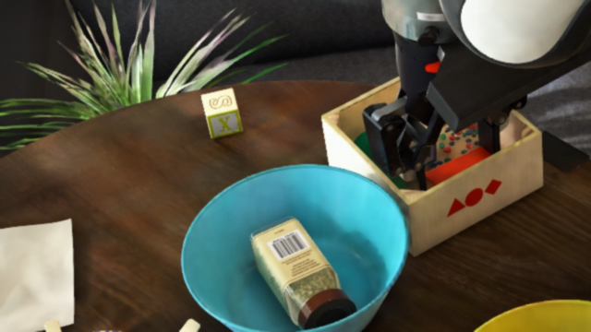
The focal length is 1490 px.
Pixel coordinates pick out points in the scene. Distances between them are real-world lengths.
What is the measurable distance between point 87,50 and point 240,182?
839 mm

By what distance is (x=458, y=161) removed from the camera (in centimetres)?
123.7

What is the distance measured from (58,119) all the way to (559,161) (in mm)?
1060

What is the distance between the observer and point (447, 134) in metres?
1.31

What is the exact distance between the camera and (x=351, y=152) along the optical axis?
1235mm

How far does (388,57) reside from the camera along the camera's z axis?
94.13 inches

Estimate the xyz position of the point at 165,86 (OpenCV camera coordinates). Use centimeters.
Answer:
(-18.3, -11.3, 210.7)

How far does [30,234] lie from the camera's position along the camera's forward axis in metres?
1.28

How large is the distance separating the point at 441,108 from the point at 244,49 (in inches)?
54.03

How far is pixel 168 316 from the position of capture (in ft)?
3.96

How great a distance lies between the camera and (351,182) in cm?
120.2

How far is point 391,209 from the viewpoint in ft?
3.85

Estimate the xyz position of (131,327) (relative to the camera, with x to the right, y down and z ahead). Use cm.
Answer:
(-13.2, 13.1, 120.4)

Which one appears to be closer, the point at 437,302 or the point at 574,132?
the point at 437,302

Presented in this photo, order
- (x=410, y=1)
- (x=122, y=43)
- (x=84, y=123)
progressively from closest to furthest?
(x=410, y=1) < (x=84, y=123) < (x=122, y=43)

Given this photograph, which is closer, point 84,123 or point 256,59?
point 84,123

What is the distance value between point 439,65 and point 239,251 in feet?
0.78
